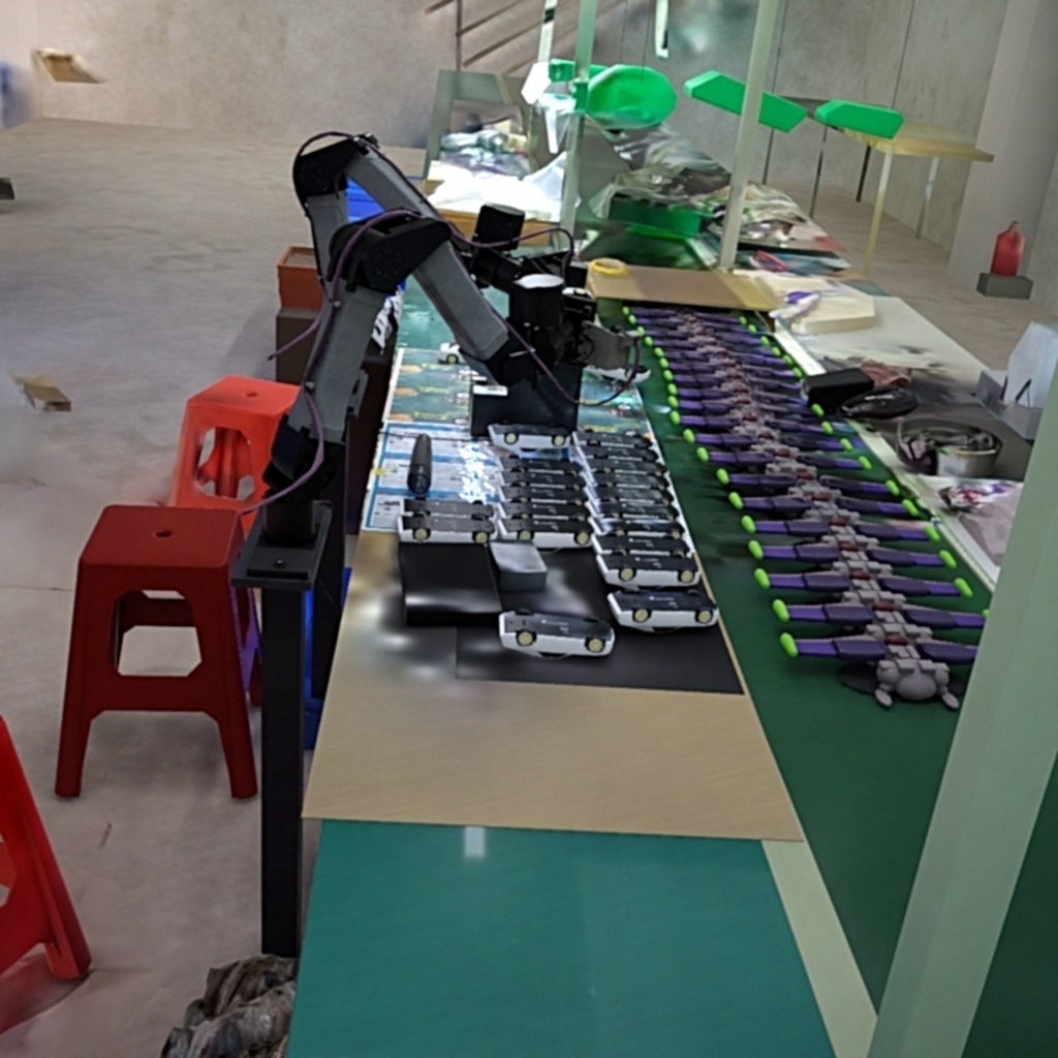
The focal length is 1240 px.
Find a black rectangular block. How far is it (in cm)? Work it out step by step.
Pixel: (458, 599)
Opposite edges: (400, 583), (494, 583)
Size in pixels = 494 - 400 = 94 px
Physical size ≈ 11.4 cm
Depth = focal length × physical size / size in pixels = 1240 × 11.4 / 94 = 150.4 cm
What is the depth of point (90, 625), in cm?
214.0
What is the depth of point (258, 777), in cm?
234.5
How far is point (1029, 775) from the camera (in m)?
0.667
